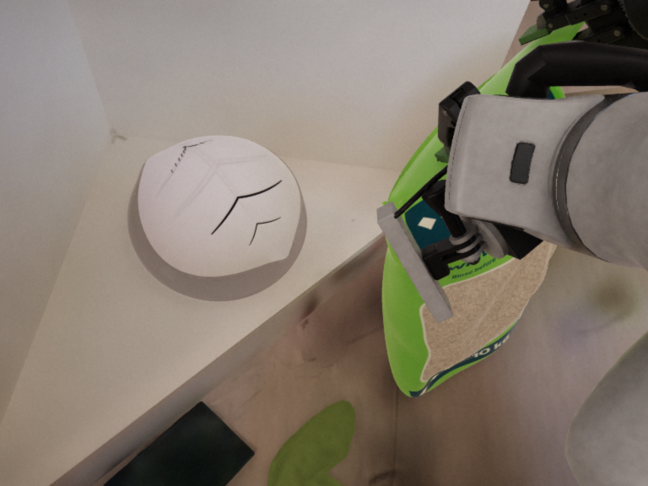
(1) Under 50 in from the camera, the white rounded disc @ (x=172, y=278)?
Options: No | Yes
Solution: Yes
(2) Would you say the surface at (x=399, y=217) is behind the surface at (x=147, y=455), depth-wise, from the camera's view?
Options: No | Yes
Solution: No
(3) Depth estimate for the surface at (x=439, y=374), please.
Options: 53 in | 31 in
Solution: 31 in
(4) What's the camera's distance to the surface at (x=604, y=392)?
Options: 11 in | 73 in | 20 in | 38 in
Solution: 11 in
